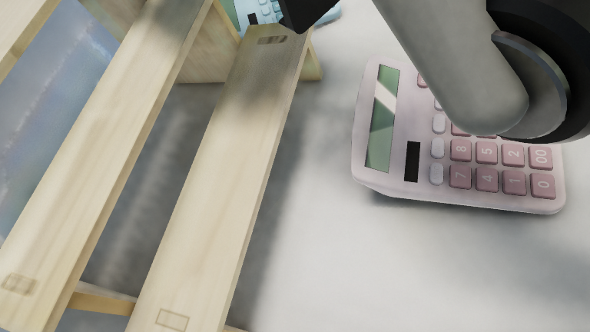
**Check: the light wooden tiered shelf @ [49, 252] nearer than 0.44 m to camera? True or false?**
true

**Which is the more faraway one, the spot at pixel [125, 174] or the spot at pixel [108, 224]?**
the spot at pixel [108, 224]

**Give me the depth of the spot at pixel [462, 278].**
about 0.240 m

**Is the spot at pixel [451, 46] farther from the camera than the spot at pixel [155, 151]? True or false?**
false

